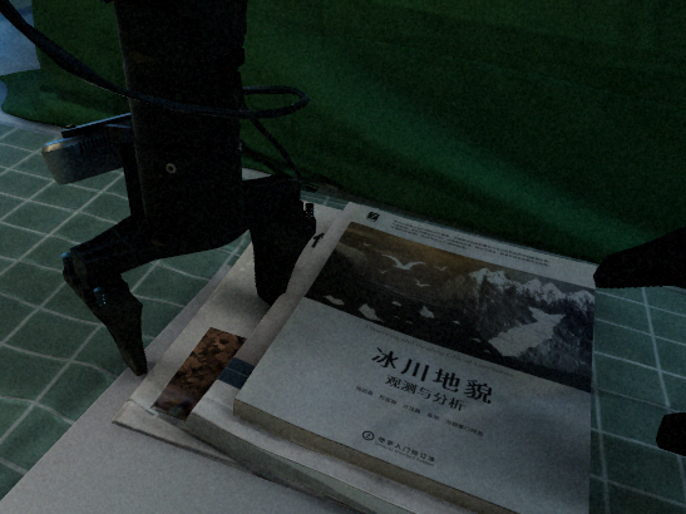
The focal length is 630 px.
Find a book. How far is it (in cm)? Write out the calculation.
Position in the image: (398, 364)
Edge pixels: (302, 298), (590, 411)
Apparent size = √((590 - 302)² + (411 - 298)²) = 309 px
Physical size ≈ 18.6 cm
Depth = focal length × physical size / apparent size = 630 × 18.6 / 309 = 37.9 cm
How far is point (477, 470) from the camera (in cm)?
32.4
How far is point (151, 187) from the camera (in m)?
0.34
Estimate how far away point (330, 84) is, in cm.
57.0
